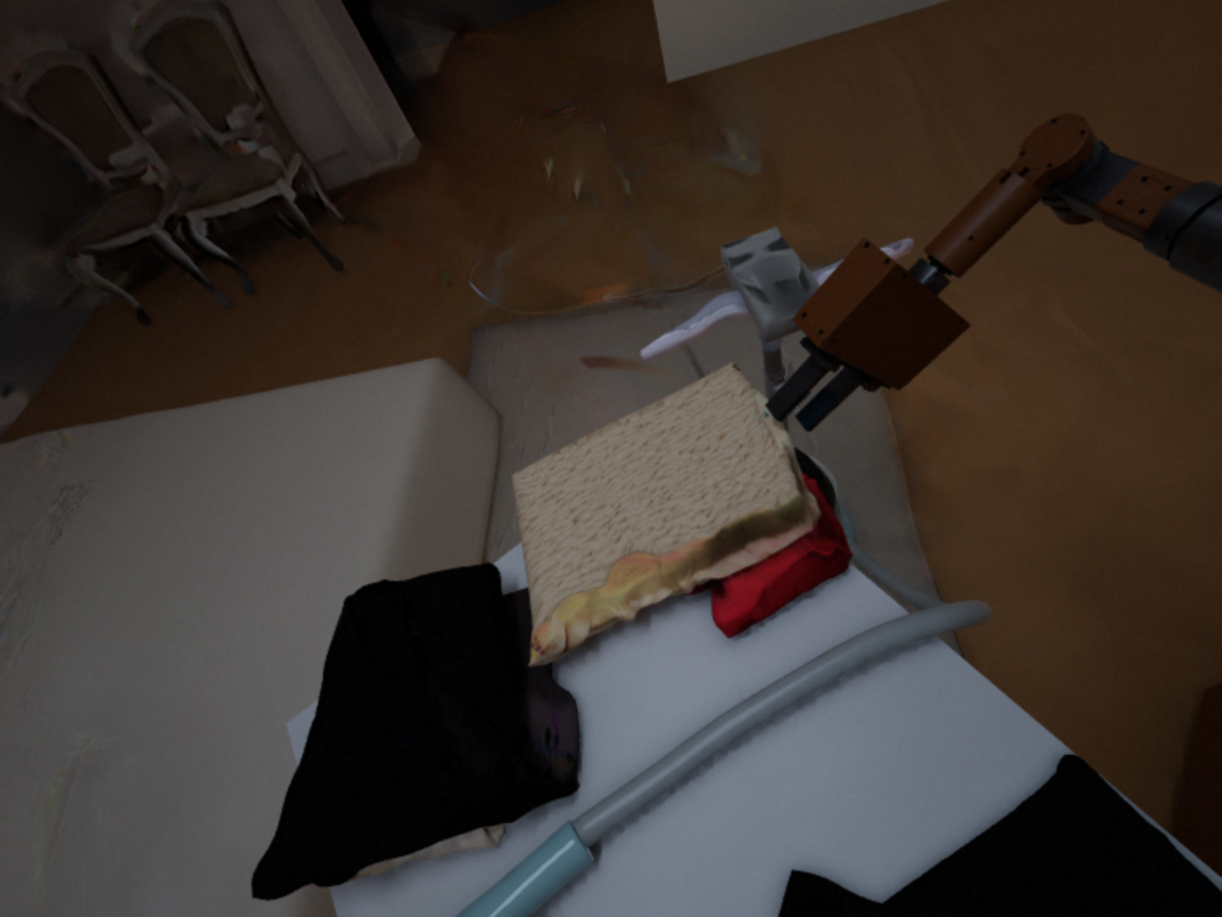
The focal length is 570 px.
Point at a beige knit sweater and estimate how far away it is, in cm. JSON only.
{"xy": [715, 516], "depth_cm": 56.9}
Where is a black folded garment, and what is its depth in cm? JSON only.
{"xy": [403, 742], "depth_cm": 51.7}
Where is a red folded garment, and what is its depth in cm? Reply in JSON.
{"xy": [750, 593], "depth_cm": 55.5}
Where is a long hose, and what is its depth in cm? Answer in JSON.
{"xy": [619, 812], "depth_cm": 49.3}
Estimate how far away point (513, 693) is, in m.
0.60
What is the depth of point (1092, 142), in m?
0.43
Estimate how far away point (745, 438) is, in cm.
60.0
